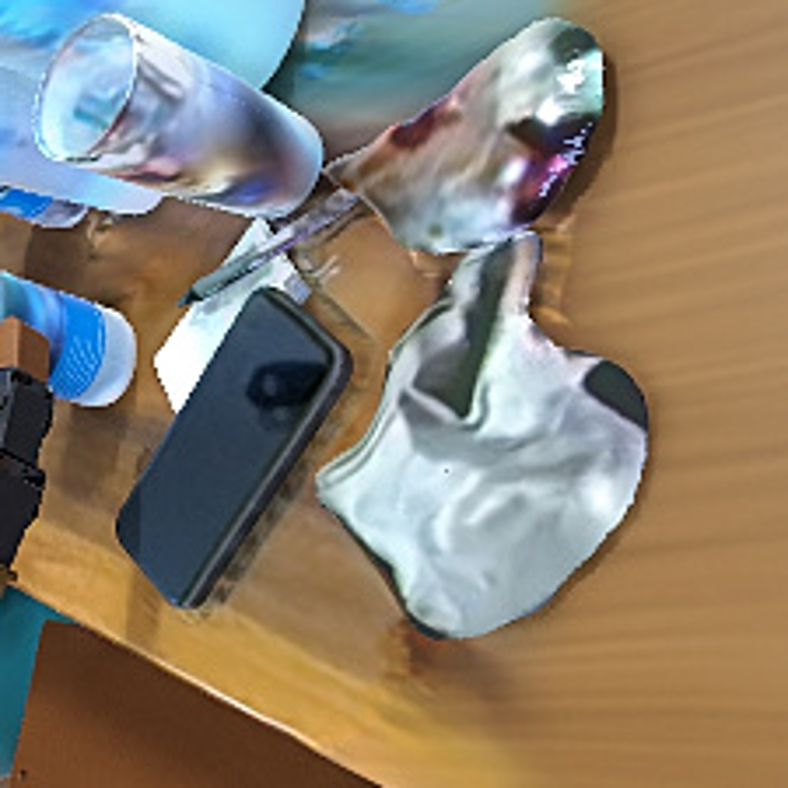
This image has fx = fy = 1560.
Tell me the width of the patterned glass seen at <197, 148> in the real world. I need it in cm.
6.7 centimetres
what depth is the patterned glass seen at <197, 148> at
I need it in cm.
74.6 centimetres
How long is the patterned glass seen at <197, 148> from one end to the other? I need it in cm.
14.6 centimetres
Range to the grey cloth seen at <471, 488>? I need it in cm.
68.3 centimetres
